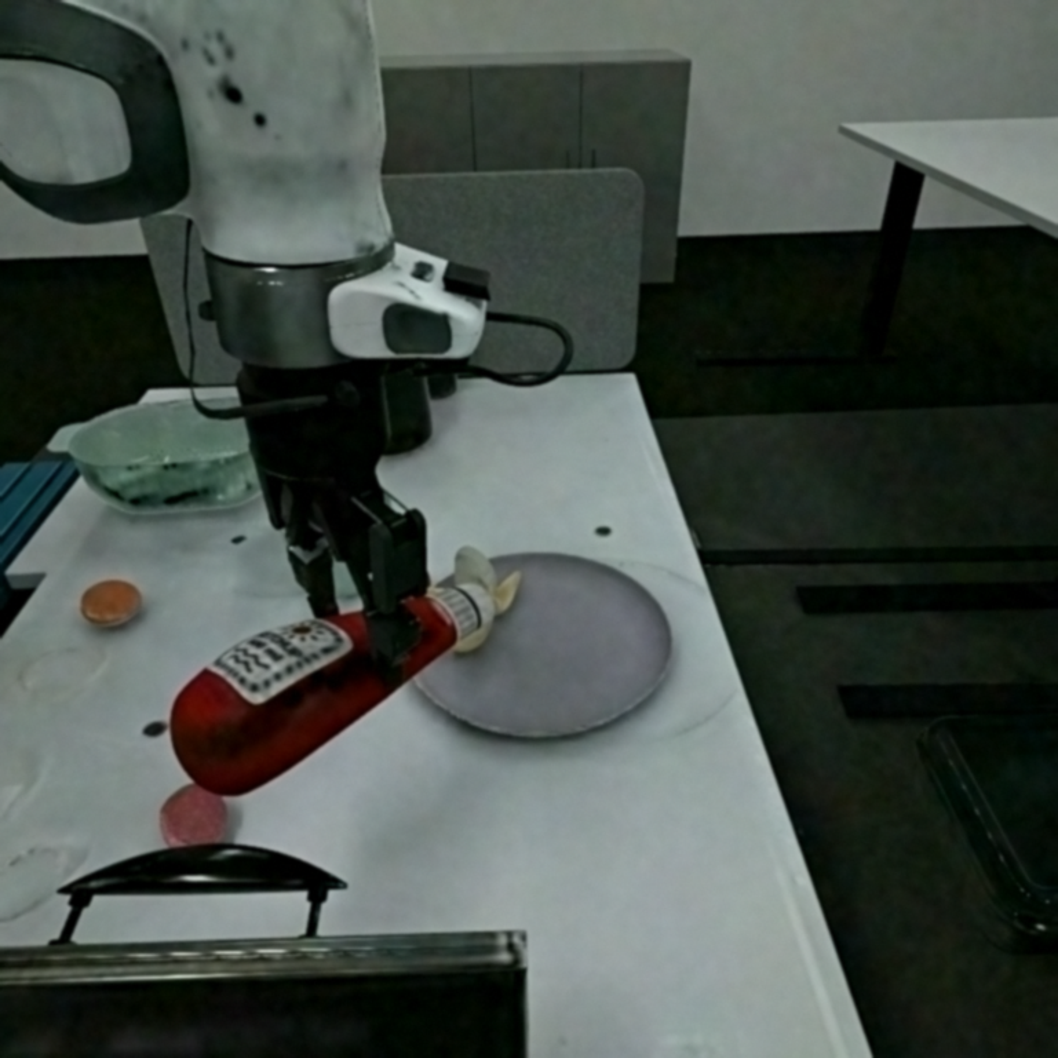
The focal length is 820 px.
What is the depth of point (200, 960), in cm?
37.6
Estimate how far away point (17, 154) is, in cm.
34.1
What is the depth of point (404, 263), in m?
0.401
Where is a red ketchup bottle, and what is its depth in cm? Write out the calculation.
Location: (248, 690)
Opposite edges: (293, 623), (362, 717)
Size in pixels = √((362 − 293)² + (717 − 623)²) = 117 px
Actual size ≈ 7.3 cm
Depth = focal length × actual size / size in pixels = 820 × 7.3 / 117 = 51.2 cm
